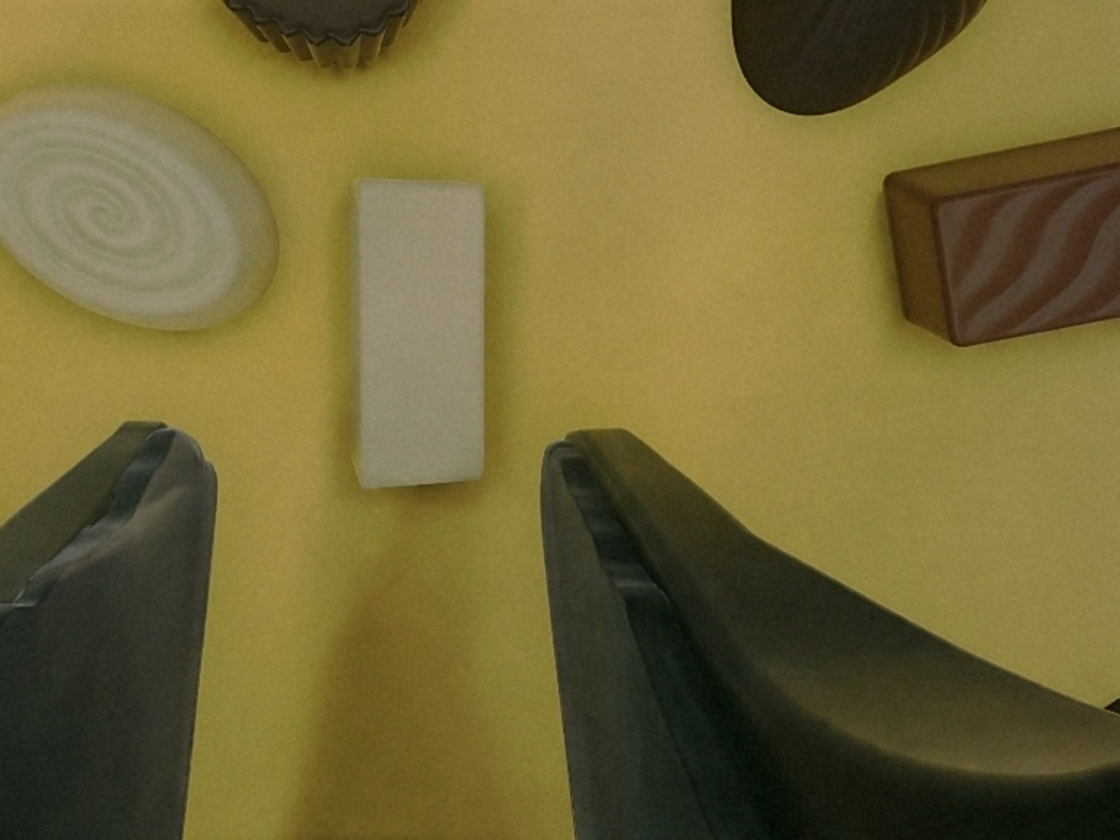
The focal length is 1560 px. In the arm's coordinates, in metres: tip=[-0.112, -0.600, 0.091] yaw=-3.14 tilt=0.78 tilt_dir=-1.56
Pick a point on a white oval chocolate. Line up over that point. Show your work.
White oval chocolate: pixel (98, 159)
Where the gripper would land: (381, 357)
Offset right in the image ~ -0.034 m
Offset up in the image ~ 0.023 m
Image right, in the arm's axes = (cos(yaw), sin(yaw)) = (cos(-3.14), sin(-3.14)) = (-1.000, -0.002)
Image up, in the arm's axes = (-sin(yaw), cos(yaw)) = (0.002, -1.000)
Move = offset right * image right + offset up * image up = -0.034 * (-1.000, -0.002) + 0.023 * (0.002, -1.000) = (0.034, -0.023) m
Target = tip + move = (-0.112, -0.600) + (0.034, -0.023) = (-0.078, -0.623) m
Distance to move = sqrt(0.034**2 + (-0.023)**2) = 0.041 m
Lined up to begin with (within 0.02 m)? 0.041 >= 0.02, so no
